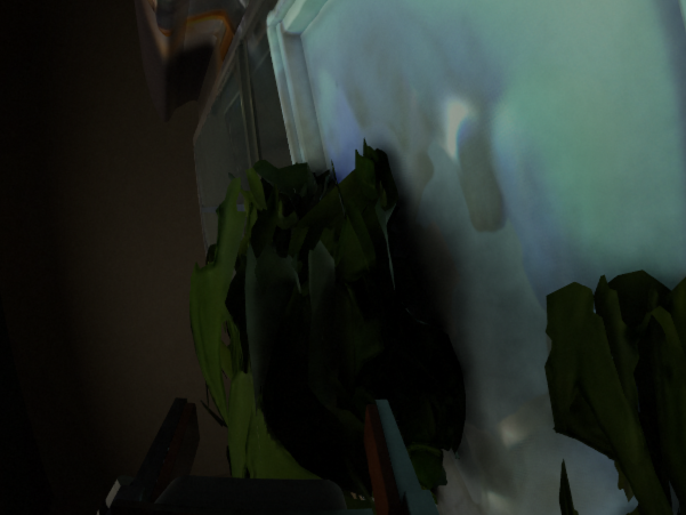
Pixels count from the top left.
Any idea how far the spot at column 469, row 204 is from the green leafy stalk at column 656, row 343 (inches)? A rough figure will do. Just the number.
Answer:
6
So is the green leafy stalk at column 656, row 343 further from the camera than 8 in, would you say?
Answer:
no
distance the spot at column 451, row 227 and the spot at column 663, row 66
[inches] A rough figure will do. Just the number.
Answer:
7
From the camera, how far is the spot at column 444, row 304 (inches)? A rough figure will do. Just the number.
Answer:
13
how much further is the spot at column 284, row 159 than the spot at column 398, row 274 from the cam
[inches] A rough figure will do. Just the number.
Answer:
18
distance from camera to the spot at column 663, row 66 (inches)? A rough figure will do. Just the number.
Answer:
5
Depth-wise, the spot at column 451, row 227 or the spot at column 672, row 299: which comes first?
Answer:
spot at column 672, row 299
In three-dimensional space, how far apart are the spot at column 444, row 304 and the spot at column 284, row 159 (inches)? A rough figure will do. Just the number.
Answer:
22
